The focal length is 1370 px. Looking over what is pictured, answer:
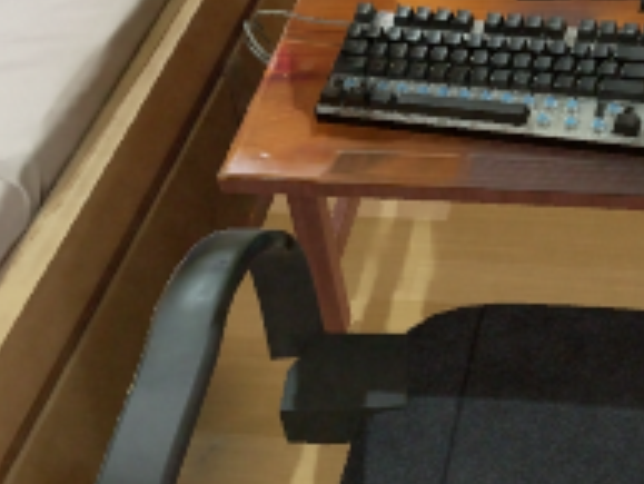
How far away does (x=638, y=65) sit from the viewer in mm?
1164

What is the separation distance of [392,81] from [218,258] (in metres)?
0.23

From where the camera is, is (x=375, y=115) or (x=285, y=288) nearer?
(x=375, y=115)

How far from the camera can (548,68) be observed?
1185 millimetres

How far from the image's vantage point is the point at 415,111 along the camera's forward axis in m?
1.19

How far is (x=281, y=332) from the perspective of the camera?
1337 millimetres

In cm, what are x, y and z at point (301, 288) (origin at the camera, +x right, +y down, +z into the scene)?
(-1.9, 4.4, 131.2)

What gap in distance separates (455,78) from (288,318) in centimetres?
29.4

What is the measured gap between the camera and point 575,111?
1159 millimetres

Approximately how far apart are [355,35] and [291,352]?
0.31m

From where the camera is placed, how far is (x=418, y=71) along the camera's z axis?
1.22m

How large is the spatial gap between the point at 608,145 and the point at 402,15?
24.6cm

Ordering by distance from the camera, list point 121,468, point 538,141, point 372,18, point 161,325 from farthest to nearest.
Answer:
point 372,18
point 538,141
point 161,325
point 121,468

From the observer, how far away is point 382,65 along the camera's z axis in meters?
1.23

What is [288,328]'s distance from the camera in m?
1.33

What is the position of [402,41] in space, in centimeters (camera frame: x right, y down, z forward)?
(7.3, -18.3, 125.0)

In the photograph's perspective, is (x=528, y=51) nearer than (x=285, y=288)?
Yes
